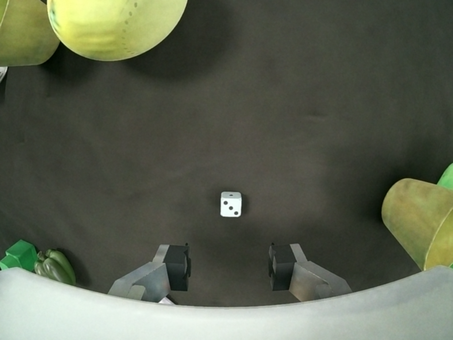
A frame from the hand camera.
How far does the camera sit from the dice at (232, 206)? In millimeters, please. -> The dice at (232, 206) sits about 166 mm away.
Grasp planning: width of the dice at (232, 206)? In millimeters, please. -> About 16 mm, judging by the image.
